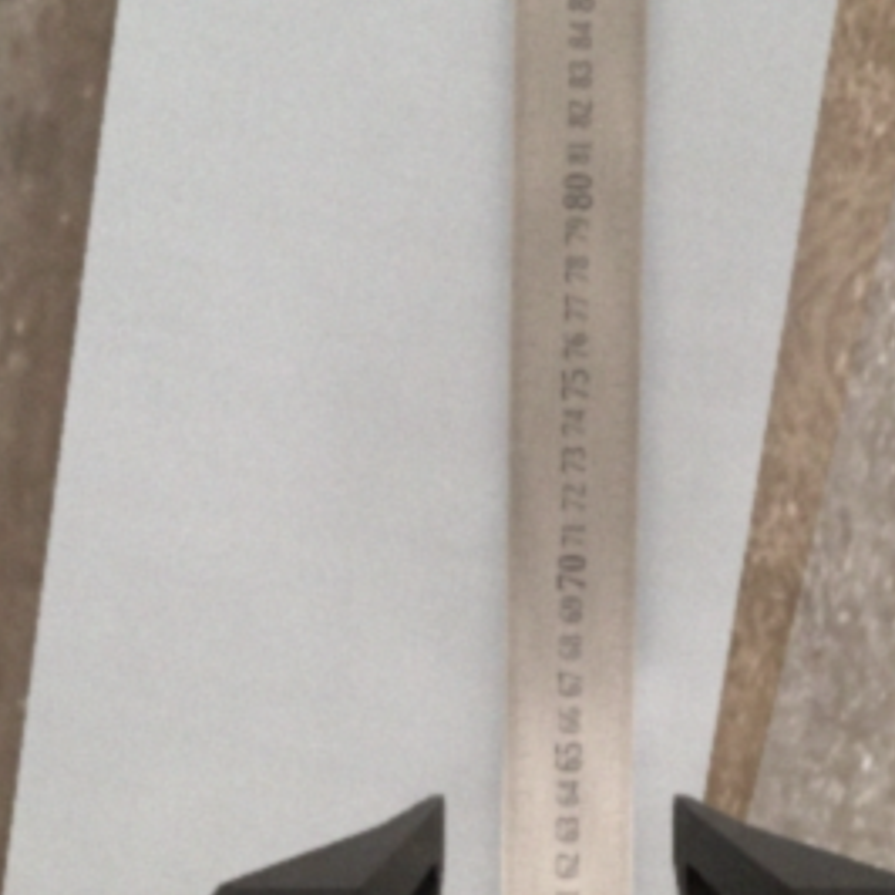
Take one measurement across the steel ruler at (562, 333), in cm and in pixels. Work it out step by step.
Physical size ≈ 3.5 cm
Edge pixels: (508, 333), (642, 335)
Apparent size = √((642 − 508)² + (335 − 333)²) = 134 px
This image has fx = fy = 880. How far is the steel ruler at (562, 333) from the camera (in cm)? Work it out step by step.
Distance from the camera = focal length × physical size ÷ apparent size = 880 × 3.5 ÷ 134 = 23.0 cm
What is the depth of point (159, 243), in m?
0.23
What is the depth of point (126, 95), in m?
0.23
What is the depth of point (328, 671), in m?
0.24
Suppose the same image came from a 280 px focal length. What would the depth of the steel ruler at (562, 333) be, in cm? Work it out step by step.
Distance from the camera = focal length × physical size ÷ apparent size = 280 × 3.5 ÷ 134 = 7.3 cm
